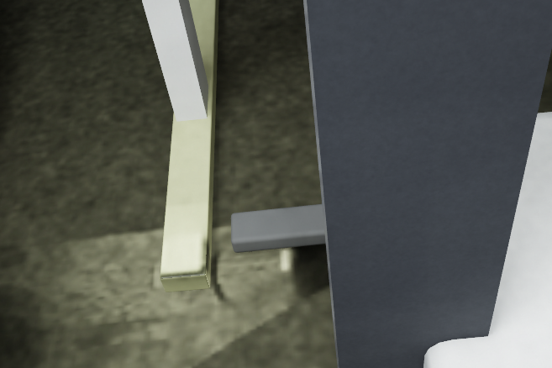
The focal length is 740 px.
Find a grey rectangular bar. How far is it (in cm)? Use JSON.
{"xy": [245, 235], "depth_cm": 104.4}
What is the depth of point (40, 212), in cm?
115.4
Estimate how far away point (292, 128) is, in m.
1.214
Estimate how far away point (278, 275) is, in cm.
103.3
